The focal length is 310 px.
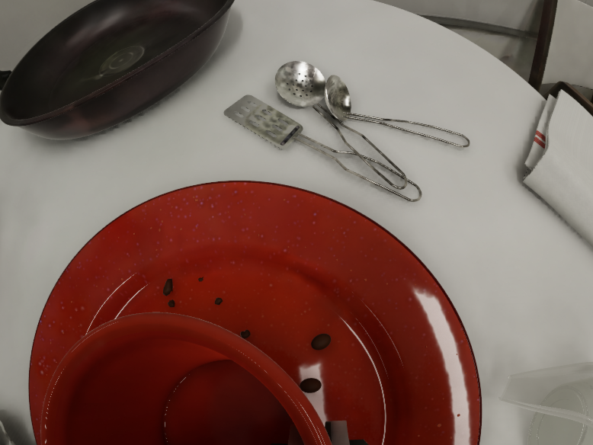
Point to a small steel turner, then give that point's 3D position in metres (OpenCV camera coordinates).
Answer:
(284, 138), at (-0.009, -0.065, 0.234)

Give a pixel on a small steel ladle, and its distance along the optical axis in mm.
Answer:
[341,100], 247 mm

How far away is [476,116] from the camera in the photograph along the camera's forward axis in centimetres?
24.8

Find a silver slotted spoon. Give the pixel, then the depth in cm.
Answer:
(310, 75), 25.7 cm

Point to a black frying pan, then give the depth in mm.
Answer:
[158, 15], 359 mm

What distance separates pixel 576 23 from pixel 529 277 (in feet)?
3.297

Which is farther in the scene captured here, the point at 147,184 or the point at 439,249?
the point at 147,184

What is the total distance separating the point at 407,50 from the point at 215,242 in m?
0.292

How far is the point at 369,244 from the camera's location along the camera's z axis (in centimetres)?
16.0

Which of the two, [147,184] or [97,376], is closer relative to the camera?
[97,376]

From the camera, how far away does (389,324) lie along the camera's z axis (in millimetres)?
146

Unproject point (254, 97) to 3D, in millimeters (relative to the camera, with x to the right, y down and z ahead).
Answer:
(-38, -112, 262)

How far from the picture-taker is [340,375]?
146mm

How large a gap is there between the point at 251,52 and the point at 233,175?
0.544 feet

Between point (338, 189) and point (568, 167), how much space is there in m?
0.190

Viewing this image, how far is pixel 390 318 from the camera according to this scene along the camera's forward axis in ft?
0.483

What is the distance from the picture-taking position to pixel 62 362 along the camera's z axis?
0.070m

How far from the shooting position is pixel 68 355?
7.1 cm

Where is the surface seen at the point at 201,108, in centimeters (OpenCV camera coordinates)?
(-8.6, -10.2, 25.9)

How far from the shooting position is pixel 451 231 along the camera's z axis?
0.197 m

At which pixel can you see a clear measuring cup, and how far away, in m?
(588,441), 0.073 m

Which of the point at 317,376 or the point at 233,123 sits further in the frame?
the point at 233,123
